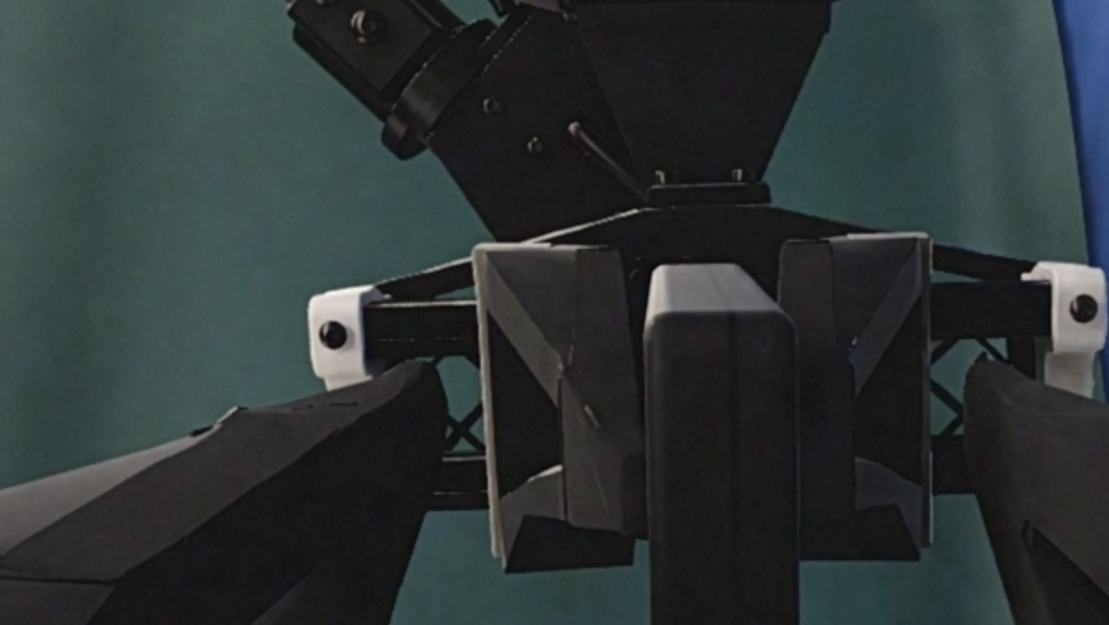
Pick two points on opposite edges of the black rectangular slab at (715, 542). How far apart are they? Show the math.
True span ≈ 1.4 cm
Edges: (648, 543), (799, 541)
Span in the image = √((799 − 648)² + (543 − 541)²) = 151 px
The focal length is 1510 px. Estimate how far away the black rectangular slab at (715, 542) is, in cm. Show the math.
Distance from the camera = focal length × true span / span in the image = 1510 × 1.4 / 151 = 14.0 cm
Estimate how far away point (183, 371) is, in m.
0.654
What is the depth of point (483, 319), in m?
0.280
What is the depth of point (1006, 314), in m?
0.287
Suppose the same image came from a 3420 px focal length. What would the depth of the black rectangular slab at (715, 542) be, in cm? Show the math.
Distance from the camera = focal length × true span / span in the image = 3420 × 1.4 / 151 = 31.7 cm
